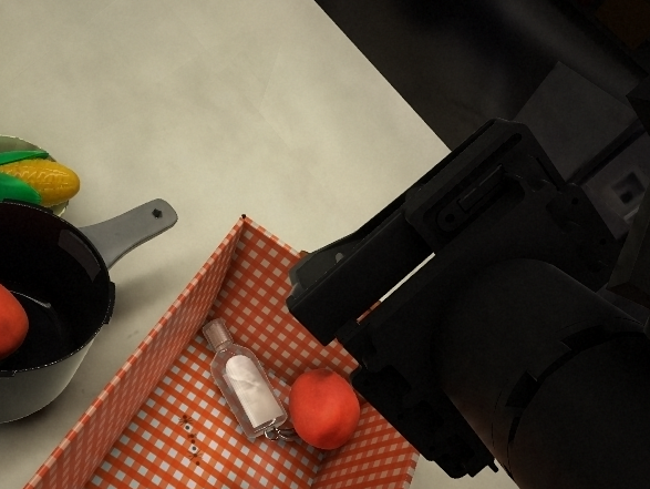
- the point at x=482, y=305 or the small clear bottle @ x=244, y=384 in front: The point at x=482, y=305.
- the point at x=174, y=129 camera distance: 648 mm.
- Euclidean the red plush fruit @ x=322, y=415–the point at x=482, y=305: 276 mm.
